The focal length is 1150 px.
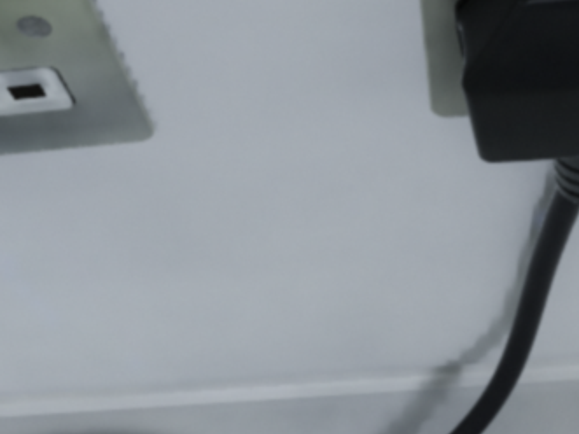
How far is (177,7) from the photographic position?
0.706 feet

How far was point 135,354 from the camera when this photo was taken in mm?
371

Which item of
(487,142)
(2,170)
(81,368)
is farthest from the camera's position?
(81,368)

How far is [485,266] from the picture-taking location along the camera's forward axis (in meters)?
0.316

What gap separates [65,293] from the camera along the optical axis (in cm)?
32.8

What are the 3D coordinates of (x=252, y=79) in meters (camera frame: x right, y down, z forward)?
(-0.008, -0.028, 0.236)

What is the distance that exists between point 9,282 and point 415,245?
11.3 centimetres

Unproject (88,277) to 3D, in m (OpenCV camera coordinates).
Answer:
(-0.056, 0.017, 0.319)

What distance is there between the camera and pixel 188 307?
1.109ft

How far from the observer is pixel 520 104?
0.206m

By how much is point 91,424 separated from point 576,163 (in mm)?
228

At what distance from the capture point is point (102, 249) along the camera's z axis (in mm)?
304

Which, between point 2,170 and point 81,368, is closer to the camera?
point 2,170

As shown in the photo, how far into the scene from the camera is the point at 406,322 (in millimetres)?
351

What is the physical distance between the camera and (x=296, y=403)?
39.1cm

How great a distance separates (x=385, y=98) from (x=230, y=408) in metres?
0.181

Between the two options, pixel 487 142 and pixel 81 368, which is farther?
pixel 81 368

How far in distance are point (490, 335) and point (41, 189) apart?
15.5 centimetres

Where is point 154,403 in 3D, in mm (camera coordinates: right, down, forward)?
(-47, 65, 399)

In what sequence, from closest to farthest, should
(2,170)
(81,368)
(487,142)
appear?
(487,142) → (2,170) → (81,368)

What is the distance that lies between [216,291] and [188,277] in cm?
1.2

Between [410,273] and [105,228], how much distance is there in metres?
0.086
